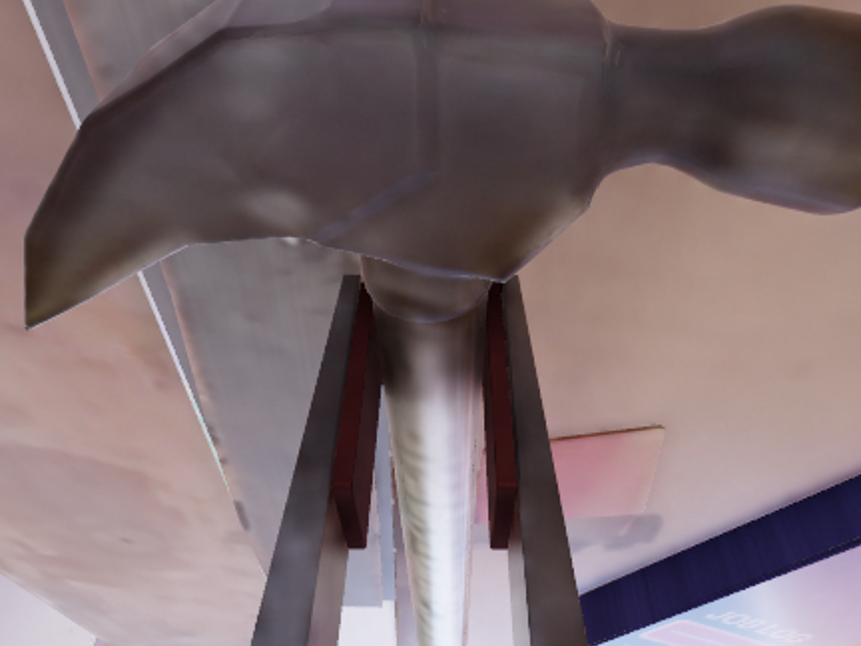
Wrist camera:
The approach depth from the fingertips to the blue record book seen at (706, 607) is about 31 mm.
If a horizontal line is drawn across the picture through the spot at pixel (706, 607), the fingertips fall above it.
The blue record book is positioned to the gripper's right.
